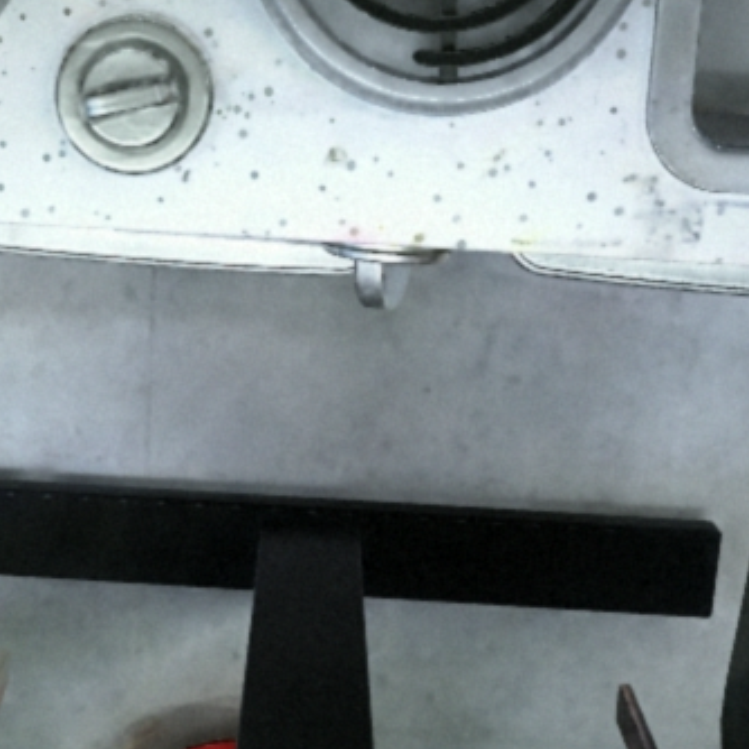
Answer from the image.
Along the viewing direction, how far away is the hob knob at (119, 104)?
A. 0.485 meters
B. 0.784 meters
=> A.
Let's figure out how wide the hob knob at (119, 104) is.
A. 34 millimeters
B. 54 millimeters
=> A.
